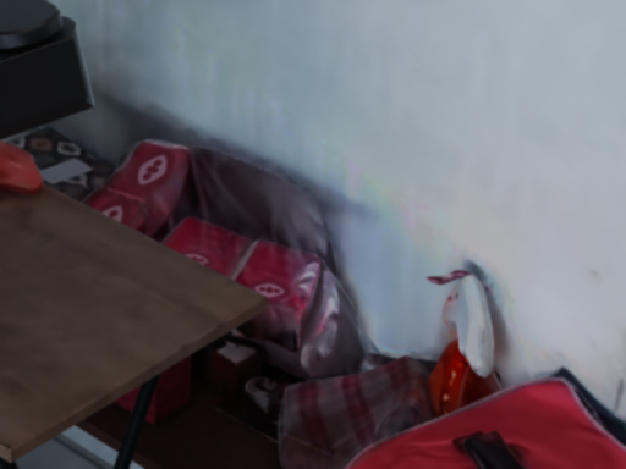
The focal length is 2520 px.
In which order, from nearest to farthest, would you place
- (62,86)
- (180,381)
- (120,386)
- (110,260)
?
(62,86) → (120,386) → (110,260) → (180,381)

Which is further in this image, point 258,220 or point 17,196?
point 258,220

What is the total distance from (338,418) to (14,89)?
79.9cm

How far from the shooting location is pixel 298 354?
3.110 meters

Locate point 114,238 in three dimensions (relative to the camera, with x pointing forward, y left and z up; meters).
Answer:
(2.862, 0.226, -0.005)

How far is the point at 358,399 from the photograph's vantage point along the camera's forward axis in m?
3.066

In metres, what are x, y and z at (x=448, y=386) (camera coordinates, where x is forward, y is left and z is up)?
(3.016, -0.162, -0.182)

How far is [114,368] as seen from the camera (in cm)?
264.5

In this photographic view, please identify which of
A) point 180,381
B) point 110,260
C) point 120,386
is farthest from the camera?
point 180,381

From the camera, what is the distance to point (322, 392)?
308.8 centimetres

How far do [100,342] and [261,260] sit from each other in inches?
19.05

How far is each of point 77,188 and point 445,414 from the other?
62.9 cm

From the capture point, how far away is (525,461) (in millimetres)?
2828

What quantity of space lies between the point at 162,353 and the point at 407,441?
0.357 meters

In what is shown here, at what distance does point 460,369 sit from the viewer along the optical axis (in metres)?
2.999

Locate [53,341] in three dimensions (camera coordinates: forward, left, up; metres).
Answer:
(2.681, 0.277, -0.114)

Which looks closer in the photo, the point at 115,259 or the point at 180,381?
the point at 115,259

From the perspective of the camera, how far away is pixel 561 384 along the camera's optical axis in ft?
9.724

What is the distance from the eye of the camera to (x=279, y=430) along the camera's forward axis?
3.057m

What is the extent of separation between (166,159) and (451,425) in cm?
57.2

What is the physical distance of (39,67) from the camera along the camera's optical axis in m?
2.411

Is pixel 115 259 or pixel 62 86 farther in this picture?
pixel 115 259

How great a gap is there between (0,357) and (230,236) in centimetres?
58.7
